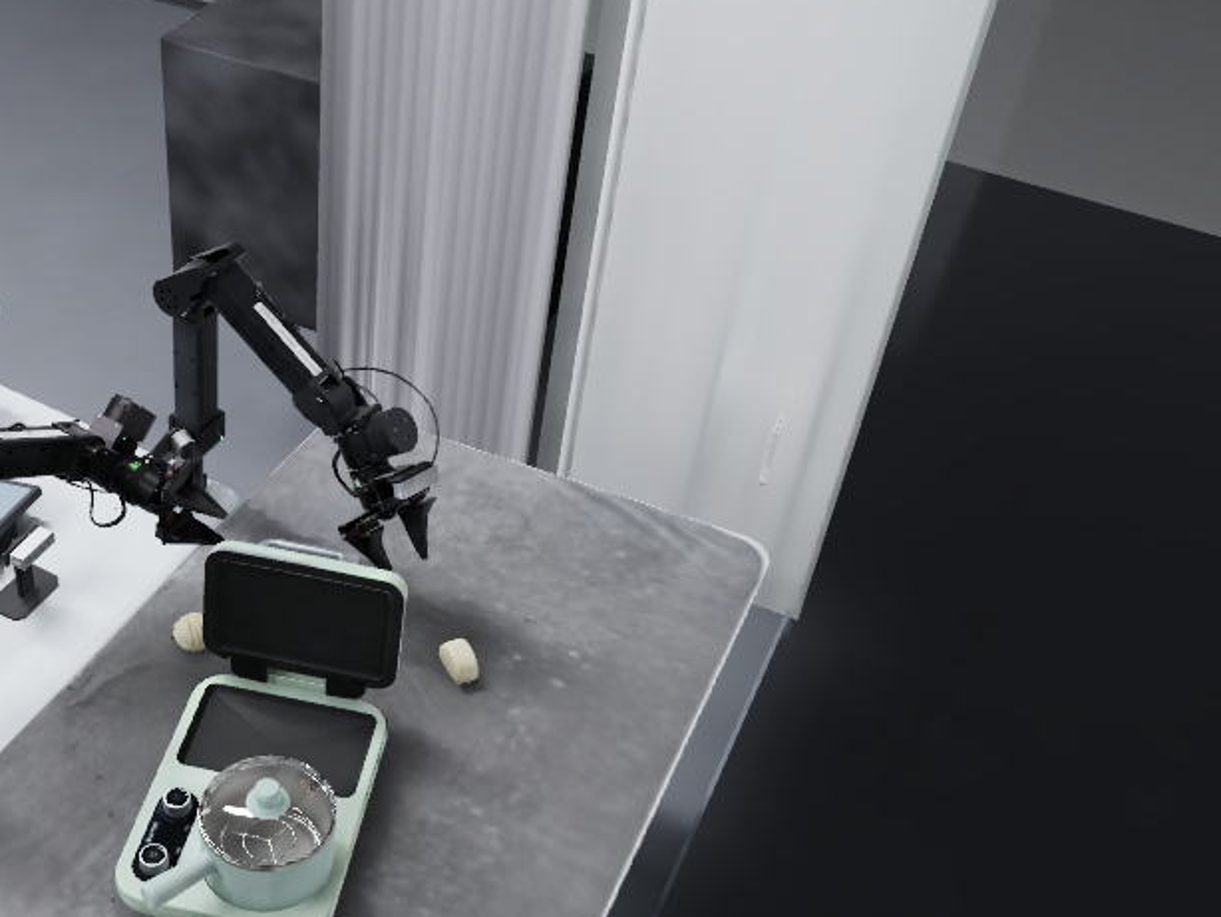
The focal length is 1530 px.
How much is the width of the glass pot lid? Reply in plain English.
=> The glass pot lid is roughly 0.16 metres across.
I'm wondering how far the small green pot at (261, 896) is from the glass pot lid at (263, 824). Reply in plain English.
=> The actual distance between the glass pot lid at (263, 824) and the small green pot at (261, 896) is close to 0.08 metres.
